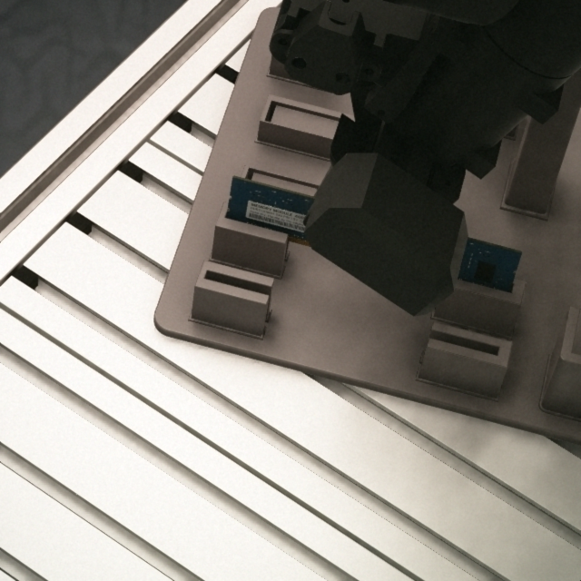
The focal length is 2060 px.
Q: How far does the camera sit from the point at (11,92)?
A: ~2.01 m
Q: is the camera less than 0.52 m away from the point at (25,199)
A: no
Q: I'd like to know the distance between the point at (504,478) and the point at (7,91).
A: ~1.20 m
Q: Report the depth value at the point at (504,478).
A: ~0.91 m
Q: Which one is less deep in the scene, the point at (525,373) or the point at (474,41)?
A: the point at (474,41)
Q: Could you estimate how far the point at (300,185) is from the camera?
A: ~0.97 m
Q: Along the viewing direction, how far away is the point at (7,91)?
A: ~2.01 m
